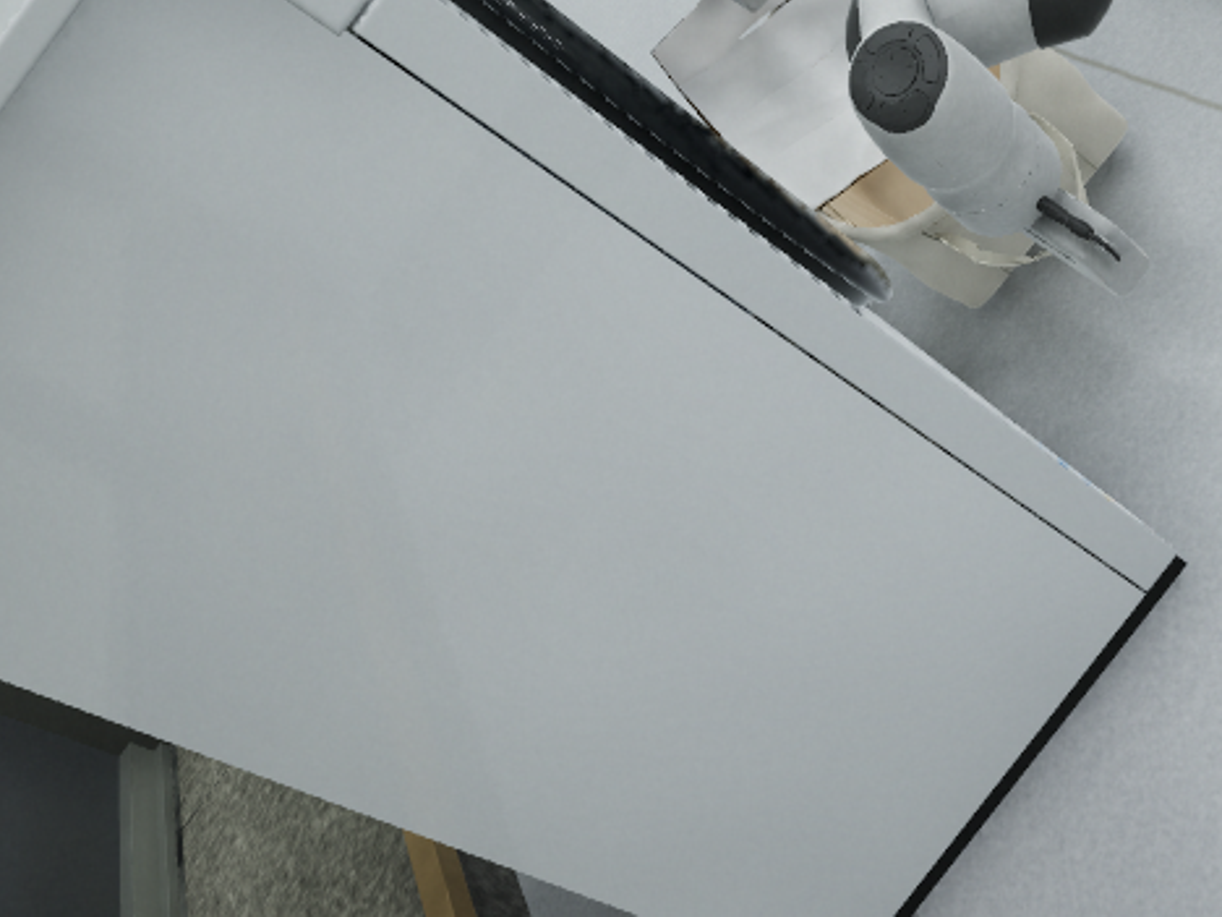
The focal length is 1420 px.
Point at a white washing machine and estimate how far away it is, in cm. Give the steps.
Location: (411, 555)
Edge pixels: (206, 757), (703, 123)
Size in pixels = √((703 − 206)² + (757 − 123)²) = 806 px
Actual size ≈ 45.3 cm
Depth = focal length × actual size / size in pixels = 1420 × 45.3 / 806 = 79.8 cm
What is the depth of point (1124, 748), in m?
1.01
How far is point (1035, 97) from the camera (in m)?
1.19
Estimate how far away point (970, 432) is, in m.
0.92
